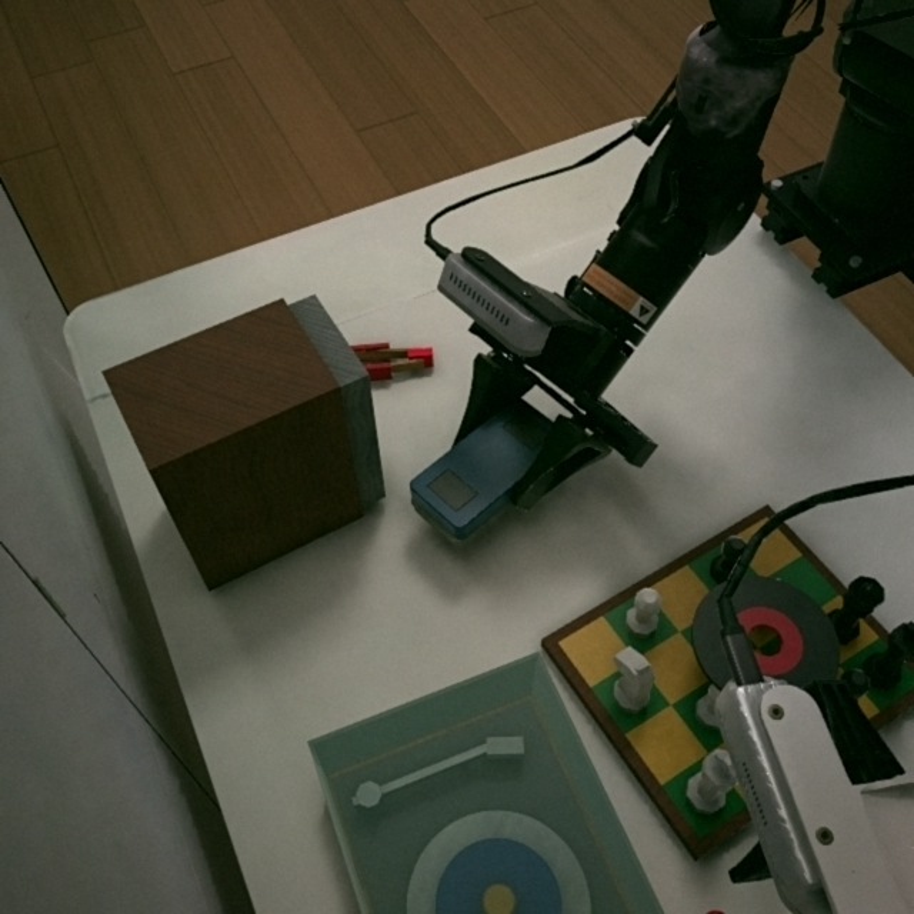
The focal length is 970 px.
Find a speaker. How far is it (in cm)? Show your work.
Pixel: (234, 449)
Edge pixels: (154, 482), (341, 391)
Span in pixels = √((341 - 154)² + (482 - 391)²) = 208 px
Real span ≈ 12.0 cm
Distance from the camera = focal length × real span / span in pixels = 970 × 12.0 / 208 = 56.0 cm
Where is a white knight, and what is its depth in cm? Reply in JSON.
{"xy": [626, 661], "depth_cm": 57.9}
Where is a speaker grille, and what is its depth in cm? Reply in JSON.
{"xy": [360, 394], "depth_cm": 59.7}
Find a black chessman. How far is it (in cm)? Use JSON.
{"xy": [859, 599], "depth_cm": 58.8}
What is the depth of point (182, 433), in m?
0.557
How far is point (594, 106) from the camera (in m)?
2.173
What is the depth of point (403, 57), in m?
2.288
